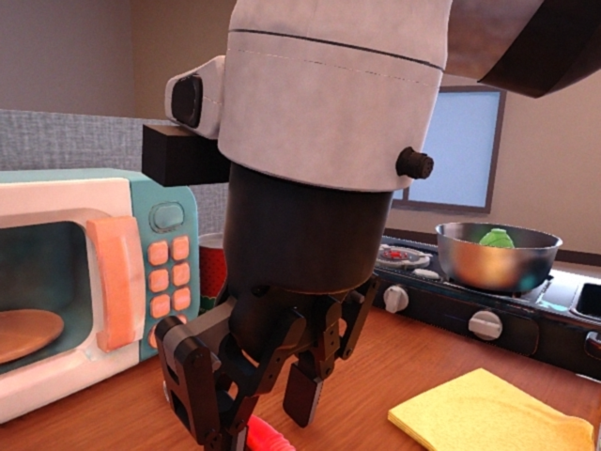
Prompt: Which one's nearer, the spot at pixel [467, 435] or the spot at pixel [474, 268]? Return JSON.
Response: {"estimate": "spot at pixel [467, 435]"}

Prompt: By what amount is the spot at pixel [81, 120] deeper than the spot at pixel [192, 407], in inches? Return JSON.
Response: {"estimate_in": 7.7}

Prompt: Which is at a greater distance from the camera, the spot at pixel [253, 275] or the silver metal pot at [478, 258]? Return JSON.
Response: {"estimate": "silver metal pot at [478, 258]"}

